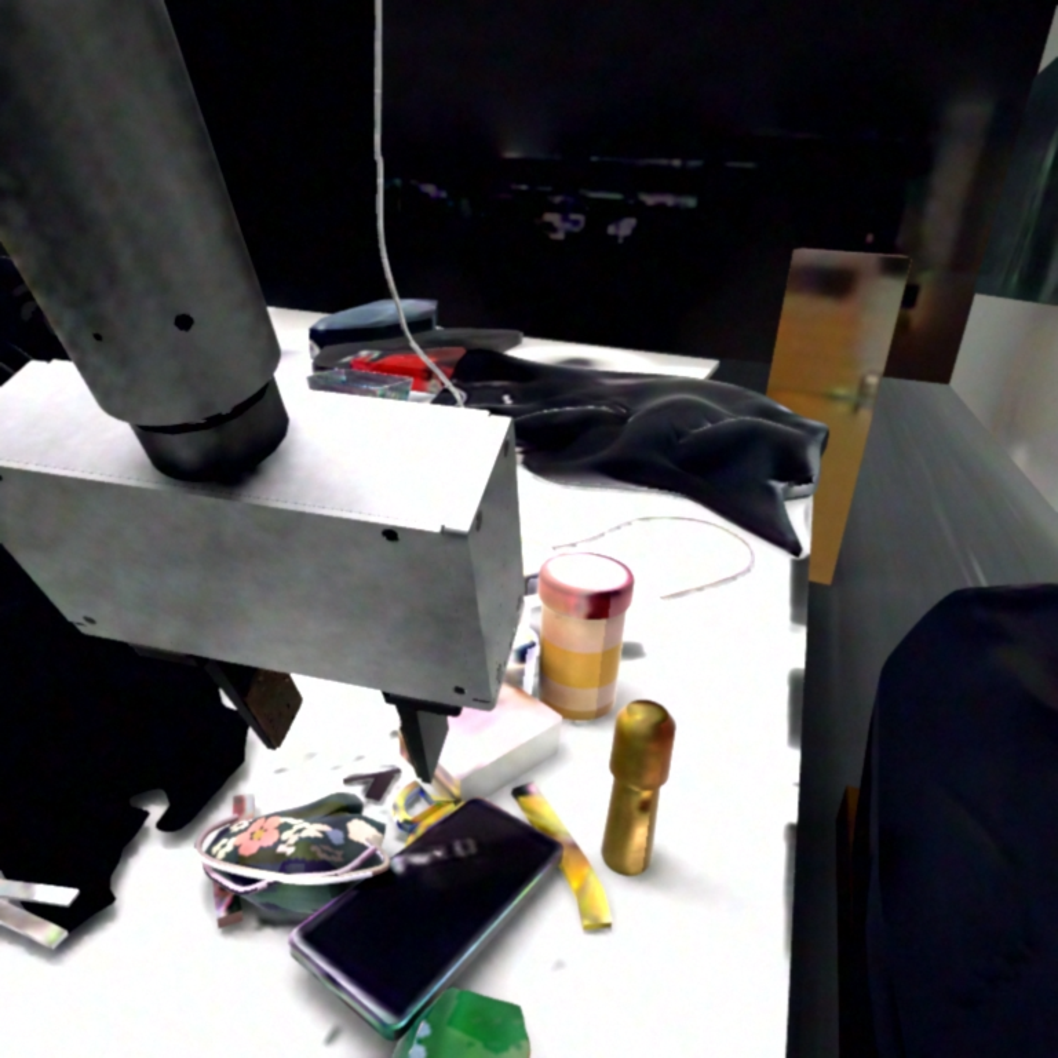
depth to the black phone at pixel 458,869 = 17 inches.
